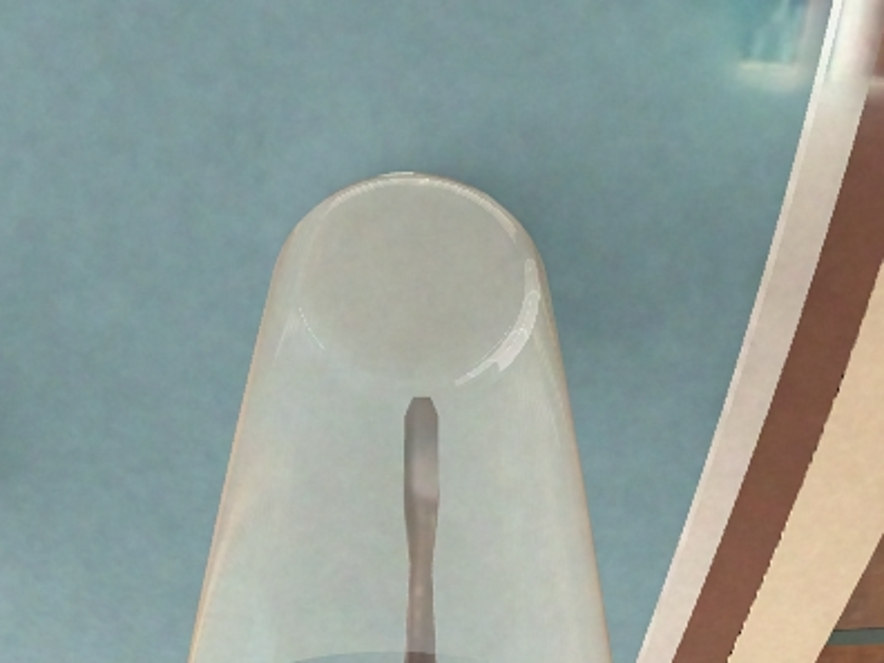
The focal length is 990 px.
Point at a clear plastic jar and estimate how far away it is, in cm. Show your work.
Position in the image: (369, 492)
Edges: (207, 561), (595, 561)
Size in pixels = 595 - 207 = 388 px
Real size ≈ 5.9 cm
Depth = focal length * real size / size in pixels = 990 * 5.9 / 388 = 15.1 cm
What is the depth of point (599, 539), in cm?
30.3
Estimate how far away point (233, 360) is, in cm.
25.8
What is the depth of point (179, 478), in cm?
28.6
